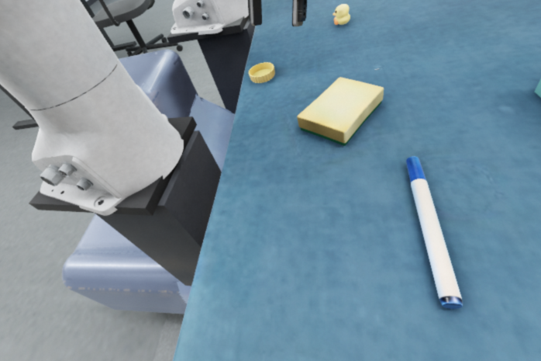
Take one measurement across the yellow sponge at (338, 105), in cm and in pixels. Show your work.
Real size ≈ 7.0 cm
Edges: (323, 92), (361, 125)
Size in the image = sqrt((361 - 323)^2 + (125 - 92)^2) = 50 px
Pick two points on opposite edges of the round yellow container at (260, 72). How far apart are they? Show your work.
Real size ≈ 4.4 cm
Edges: (249, 75), (274, 69)
Size in the image = sqrt((274 - 249)^2 + (75 - 69)^2) = 26 px
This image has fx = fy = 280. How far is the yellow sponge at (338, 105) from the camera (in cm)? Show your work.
Depth = focal length * real size / size in the image = 280 * 7.0 / 50 = 39.2 cm
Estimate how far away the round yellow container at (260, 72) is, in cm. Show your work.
Depth = focal length * real size / size in the image = 280 * 4.4 / 26 = 47.4 cm
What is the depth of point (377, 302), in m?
0.229
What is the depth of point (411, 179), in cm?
28.5
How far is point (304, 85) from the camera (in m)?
0.459
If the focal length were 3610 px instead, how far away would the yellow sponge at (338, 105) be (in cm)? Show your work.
Depth = focal length * real size / size in the image = 3610 * 7.0 / 50 = 505.4 cm
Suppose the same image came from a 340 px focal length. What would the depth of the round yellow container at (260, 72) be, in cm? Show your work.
Depth = focal length * real size / size in the image = 340 * 4.4 / 26 = 57.5 cm
